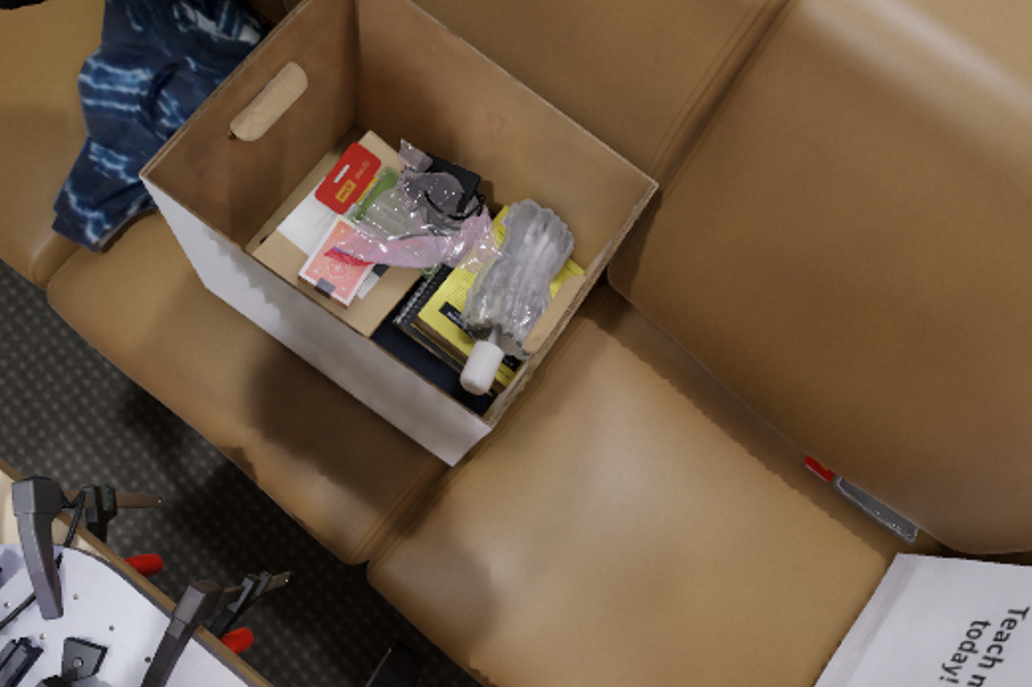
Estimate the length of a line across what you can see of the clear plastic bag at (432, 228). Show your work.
Physical size ~ 14.7 cm
Endpoints: (373, 201), (490, 256)
Apparent size = sqrt((490 - 373)**2 + (256 - 201)**2) = 129 px
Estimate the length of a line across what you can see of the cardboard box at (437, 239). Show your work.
Physical size ~ 40.2 cm
Endpoints: (224, 81), (561, 331)
Apparent size = sqrt((561 - 224)**2 + (331 - 81)**2) = 420 px
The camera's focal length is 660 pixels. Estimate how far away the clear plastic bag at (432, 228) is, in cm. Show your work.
Distance from the camera = focal length * physical size / apparent size = 660 * 14.7 / 129 = 75.2 cm
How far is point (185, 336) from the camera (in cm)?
85.6
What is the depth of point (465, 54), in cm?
67.2
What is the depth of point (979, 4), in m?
0.505
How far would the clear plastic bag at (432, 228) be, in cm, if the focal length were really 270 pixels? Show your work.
Distance from the camera = focal length * physical size / apparent size = 270 * 14.7 / 129 = 30.8 cm
